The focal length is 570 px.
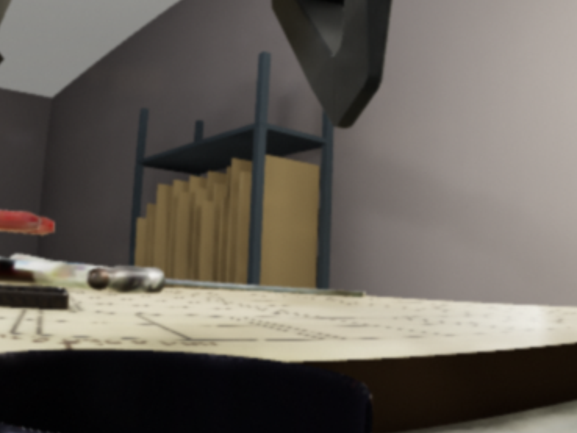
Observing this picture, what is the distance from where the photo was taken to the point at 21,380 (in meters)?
0.07

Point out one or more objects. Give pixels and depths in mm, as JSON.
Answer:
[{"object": "hammer", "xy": [94, 277], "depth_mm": 383}]

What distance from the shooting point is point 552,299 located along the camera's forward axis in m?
1.80

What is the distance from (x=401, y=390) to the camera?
0.12 metres

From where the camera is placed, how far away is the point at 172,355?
7.9cm

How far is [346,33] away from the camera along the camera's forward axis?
105 millimetres

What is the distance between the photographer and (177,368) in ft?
0.26

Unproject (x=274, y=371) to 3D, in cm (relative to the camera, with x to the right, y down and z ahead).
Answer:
(-0.2, 2.1, 7.5)

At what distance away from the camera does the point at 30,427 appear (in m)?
0.07

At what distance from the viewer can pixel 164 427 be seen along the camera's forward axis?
7.7 cm
